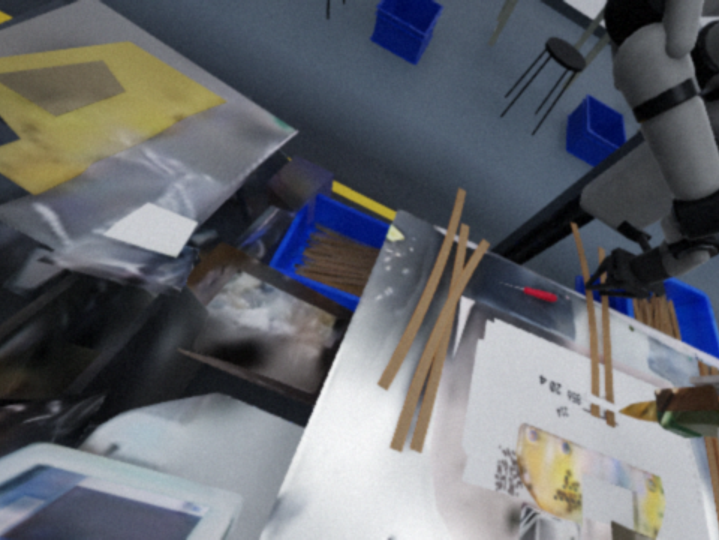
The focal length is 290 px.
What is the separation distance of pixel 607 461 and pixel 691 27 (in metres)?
0.596

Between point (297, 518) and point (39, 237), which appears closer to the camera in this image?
point (297, 518)

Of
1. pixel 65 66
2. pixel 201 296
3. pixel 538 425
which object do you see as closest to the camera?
pixel 538 425

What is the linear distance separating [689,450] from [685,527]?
0.128 meters

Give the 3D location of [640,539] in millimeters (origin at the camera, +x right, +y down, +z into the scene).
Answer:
(397, 377, 355)

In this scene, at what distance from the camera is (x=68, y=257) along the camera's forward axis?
26.92 inches

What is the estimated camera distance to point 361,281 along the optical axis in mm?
1399

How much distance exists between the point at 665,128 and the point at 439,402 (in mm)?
473

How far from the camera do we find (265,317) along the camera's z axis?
3.595 feet

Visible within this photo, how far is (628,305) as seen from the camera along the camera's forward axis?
86.5cm

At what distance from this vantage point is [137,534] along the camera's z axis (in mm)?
324

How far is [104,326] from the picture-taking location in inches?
37.43

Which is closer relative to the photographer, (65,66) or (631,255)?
(631,255)

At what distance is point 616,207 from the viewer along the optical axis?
2.159ft

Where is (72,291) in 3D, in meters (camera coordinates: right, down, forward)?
(-0.645, 0.051, 0.792)

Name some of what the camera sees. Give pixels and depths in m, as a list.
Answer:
- brown stick (595, 353): 0.498 m

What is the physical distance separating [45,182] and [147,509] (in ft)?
2.392

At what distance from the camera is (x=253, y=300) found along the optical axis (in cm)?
113.2
